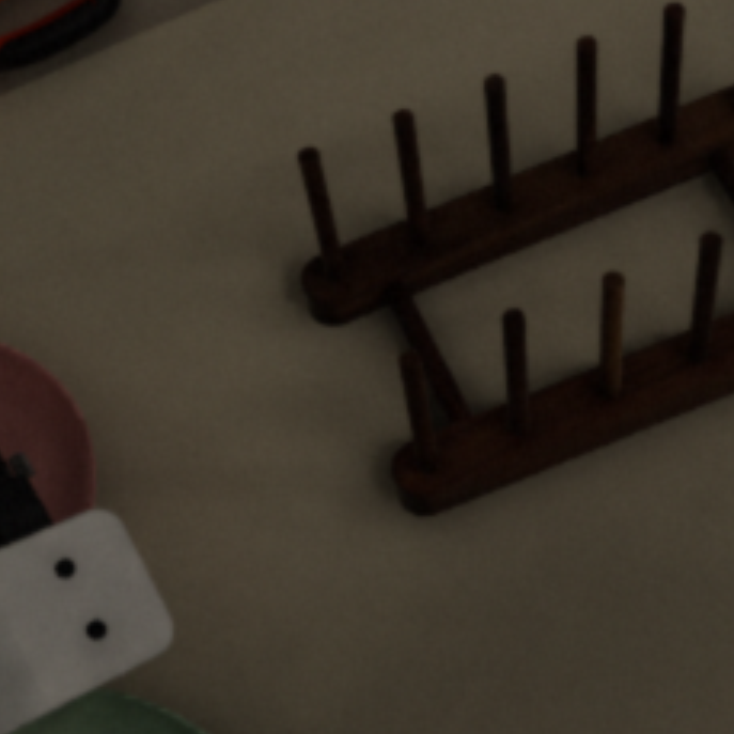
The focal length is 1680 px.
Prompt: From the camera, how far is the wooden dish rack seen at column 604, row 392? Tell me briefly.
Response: Looks like 63.3 cm.

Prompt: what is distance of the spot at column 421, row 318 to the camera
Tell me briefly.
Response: About 67.1 cm.

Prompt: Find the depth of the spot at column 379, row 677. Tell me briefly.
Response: Estimated at 61.0 cm.

